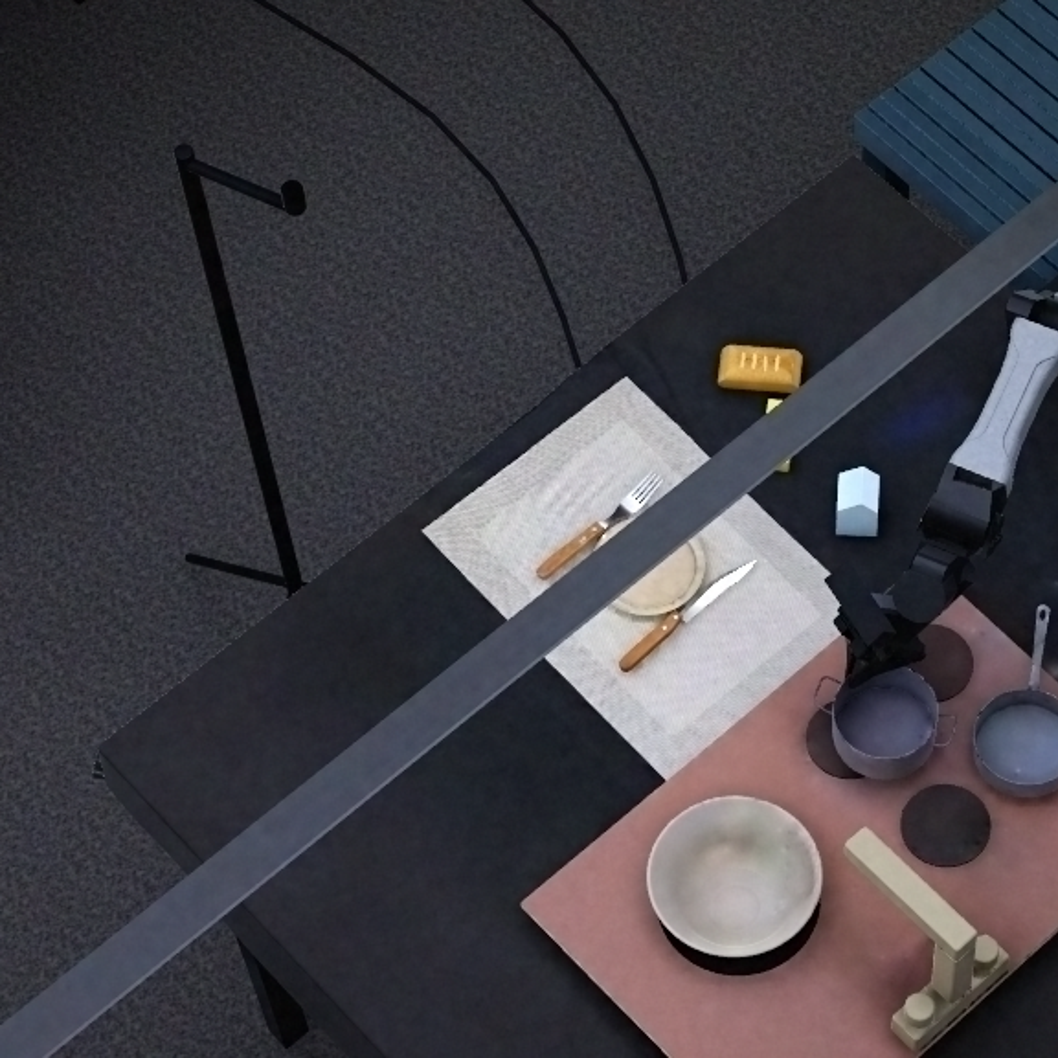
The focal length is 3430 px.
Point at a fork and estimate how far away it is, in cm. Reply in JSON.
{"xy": [546, 570], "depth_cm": 391.9}
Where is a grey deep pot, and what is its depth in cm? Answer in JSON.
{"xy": [889, 720], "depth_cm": 375.7}
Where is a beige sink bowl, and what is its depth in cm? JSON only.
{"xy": [742, 899], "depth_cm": 372.0}
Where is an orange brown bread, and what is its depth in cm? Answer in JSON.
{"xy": [779, 362], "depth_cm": 403.3}
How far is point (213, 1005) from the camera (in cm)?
455.7
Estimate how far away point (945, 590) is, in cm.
353.5
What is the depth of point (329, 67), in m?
5.34
